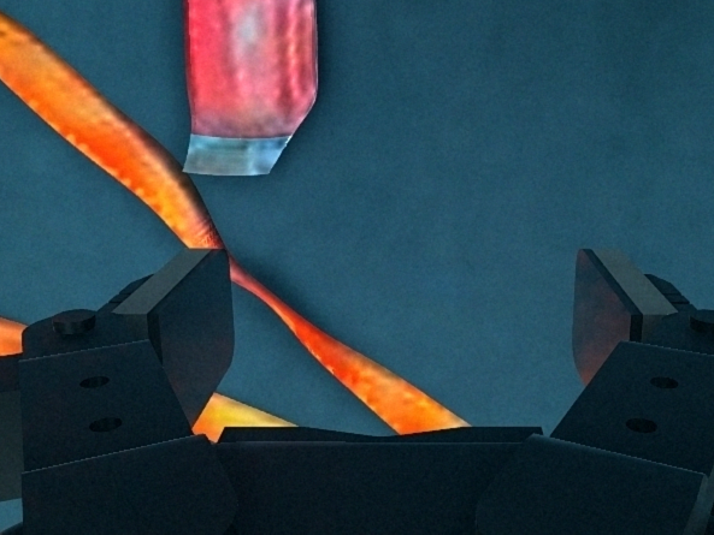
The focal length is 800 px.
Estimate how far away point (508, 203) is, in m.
0.246
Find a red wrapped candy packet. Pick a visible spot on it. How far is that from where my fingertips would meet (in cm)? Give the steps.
Where the fingertips would meet: pixel (402, 303), depth ≈ 14.4 cm
Red wrapped candy packet: pixel (226, 24), depth ≈ 21.9 cm
Forward = object depth - fingertip depth = 21.9 - 14.4 = 7.5 cm
Right of the fingertips ≈ -5.0 cm
Down from the fingertips ≈ -7.1 cm
Distance = √(forward² + right² + down²) = √(7.5² + (-5.0)² + (-7.1)²) = 11.5 cm
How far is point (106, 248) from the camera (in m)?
0.250
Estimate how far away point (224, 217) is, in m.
0.247
